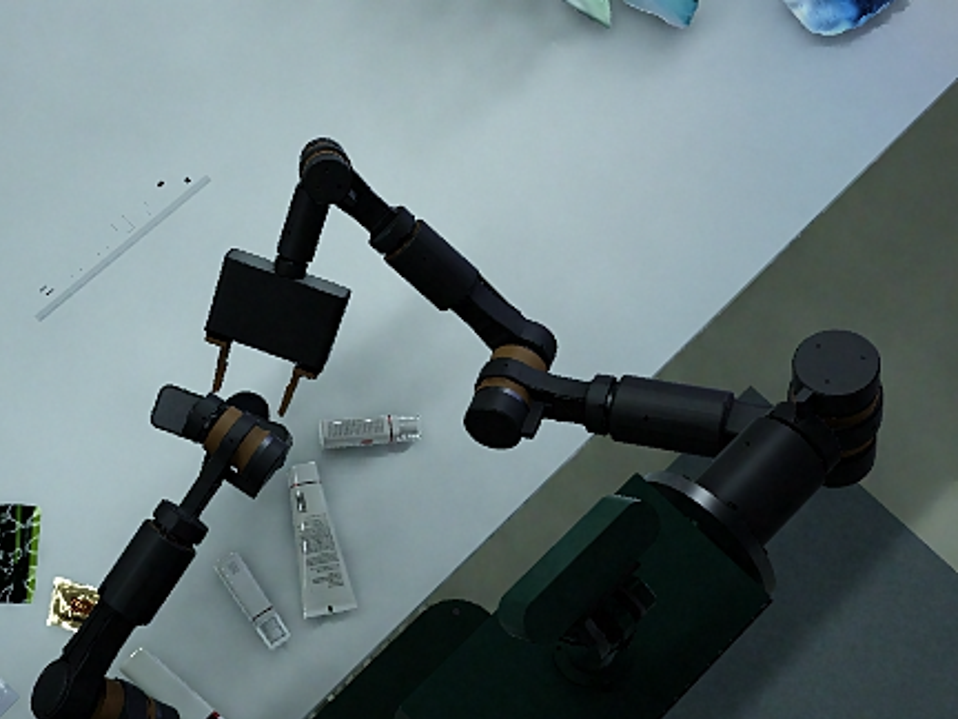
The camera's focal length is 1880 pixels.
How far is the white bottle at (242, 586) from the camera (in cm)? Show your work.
Physical size ≈ 8.9 cm
Opposite edges: (223, 557), (265, 620)
Apparent size = sqrt((265 - 223)^2 + (620 - 557)^2) = 76 px
Depth = focal length * physical size / apparent size = 1880 * 8.9 / 76 = 220.2 cm
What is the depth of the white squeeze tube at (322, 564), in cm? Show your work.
Physical size ≈ 15.5 cm
Opposite edges: (309, 481), (330, 612)
Apparent size = sqrt((330 - 309)^2 + (612 - 481)^2) = 133 px
Depth = focal length * physical size / apparent size = 1880 * 15.5 / 133 = 219.1 cm
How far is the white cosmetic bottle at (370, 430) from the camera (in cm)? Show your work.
Physical size ≈ 9.5 cm
Opposite edges: (319, 434), (398, 428)
Apparent size = sqrt((398 - 319)^2 + (434 - 428)^2) = 79 px
Depth = focal length * physical size / apparent size = 1880 * 9.5 / 79 = 226.1 cm
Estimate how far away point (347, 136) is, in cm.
241.5
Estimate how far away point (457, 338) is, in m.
2.327
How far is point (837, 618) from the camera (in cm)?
302.5
